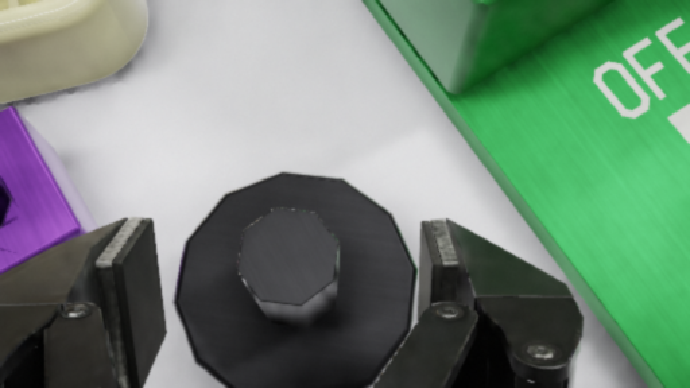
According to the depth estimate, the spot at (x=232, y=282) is 19 centimeters from the camera.
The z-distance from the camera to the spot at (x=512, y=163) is 22 centimeters.
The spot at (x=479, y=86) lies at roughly 23 centimeters from the camera.
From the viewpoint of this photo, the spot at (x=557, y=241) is 22 centimeters away.
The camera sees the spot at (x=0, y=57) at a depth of 22 centimeters.
